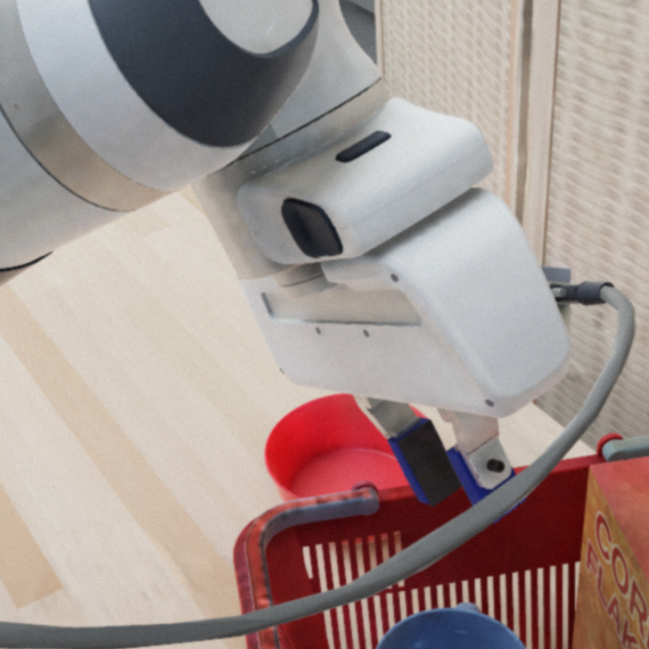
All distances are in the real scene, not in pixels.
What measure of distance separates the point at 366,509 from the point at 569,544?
0.405 feet

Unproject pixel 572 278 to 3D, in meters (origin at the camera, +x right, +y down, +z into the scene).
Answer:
(0.194, -0.035, 0.944)

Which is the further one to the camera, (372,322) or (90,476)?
(90,476)

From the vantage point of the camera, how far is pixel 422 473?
53.9 cm

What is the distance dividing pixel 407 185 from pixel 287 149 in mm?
56

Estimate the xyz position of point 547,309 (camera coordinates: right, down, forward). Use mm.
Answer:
(78, -5, 421)

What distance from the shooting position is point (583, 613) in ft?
2.085

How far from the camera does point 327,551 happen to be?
2.056ft

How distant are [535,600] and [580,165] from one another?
0.360 m

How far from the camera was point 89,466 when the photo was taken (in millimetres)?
864

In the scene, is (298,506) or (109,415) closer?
(298,506)

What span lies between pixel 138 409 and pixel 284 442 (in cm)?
15.1

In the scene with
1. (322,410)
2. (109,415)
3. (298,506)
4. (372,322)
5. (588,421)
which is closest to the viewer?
(588,421)

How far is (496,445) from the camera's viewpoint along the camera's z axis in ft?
1.609

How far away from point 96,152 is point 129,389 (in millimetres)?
587

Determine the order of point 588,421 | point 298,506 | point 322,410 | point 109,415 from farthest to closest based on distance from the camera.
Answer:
1. point 109,415
2. point 322,410
3. point 298,506
4. point 588,421

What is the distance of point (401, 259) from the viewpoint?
41.1 centimetres

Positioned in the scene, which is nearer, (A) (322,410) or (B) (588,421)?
(B) (588,421)

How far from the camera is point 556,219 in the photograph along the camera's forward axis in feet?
3.063

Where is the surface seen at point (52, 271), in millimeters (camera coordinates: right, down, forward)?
(-253, -49, 1091)

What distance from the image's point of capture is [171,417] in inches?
35.61

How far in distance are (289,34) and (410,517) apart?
31.3 centimetres

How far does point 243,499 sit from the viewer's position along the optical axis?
0.824m
